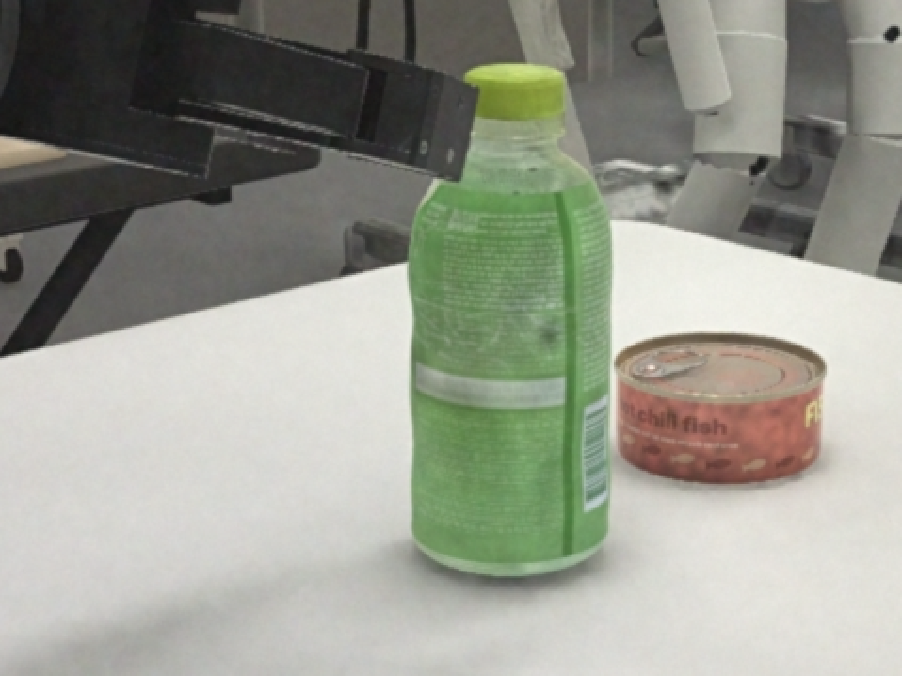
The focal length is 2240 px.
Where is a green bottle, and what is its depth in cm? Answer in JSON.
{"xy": [481, 467], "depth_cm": 67.4}
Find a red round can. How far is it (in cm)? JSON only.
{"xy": [761, 405], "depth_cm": 76.1}
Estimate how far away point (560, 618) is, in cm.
66.0
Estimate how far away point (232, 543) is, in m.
0.713
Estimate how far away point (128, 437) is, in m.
0.808
